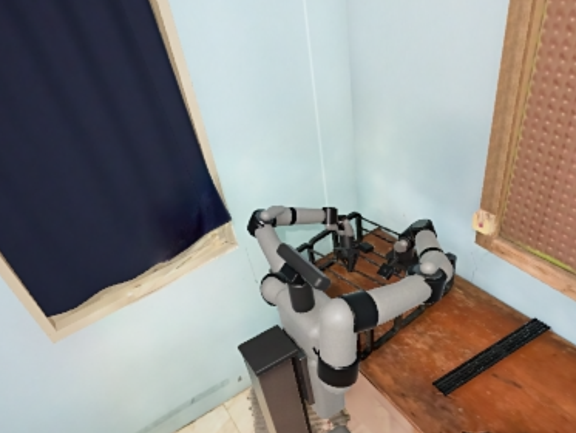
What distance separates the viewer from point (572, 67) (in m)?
1.152

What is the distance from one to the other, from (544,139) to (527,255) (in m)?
0.372

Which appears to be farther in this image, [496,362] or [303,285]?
[496,362]

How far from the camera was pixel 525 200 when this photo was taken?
4.542 feet

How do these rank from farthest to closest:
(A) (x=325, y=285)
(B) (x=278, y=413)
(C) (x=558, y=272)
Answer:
1. (C) (x=558, y=272)
2. (B) (x=278, y=413)
3. (A) (x=325, y=285)

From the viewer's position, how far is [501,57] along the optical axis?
4.177 feet

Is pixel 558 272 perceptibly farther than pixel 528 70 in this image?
Yes

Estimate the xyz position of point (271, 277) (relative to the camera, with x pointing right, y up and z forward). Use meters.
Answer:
(-0.050, -0.191, 1.176)

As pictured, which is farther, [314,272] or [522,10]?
[522,10]

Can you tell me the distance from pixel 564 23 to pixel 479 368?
0.982 meters

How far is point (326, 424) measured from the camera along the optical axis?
2.083 meters

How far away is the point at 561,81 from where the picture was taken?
118.3 centimetres

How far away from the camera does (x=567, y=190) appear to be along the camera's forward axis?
1.268 m

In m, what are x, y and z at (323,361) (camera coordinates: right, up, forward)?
(0.081, -0.343, 0.933)

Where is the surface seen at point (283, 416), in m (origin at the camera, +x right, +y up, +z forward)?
(-0.011, -0.584, 1.126)

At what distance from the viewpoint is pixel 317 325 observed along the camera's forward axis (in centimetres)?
98.4

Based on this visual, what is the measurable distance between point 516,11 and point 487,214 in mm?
596

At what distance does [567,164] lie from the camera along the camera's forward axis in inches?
48.92

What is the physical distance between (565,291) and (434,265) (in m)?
0.597

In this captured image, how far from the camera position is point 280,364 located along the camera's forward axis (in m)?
1.013

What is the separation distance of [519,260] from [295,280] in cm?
88.2

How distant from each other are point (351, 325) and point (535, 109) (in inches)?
32.07

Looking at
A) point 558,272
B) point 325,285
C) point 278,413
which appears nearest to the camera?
point 325,285
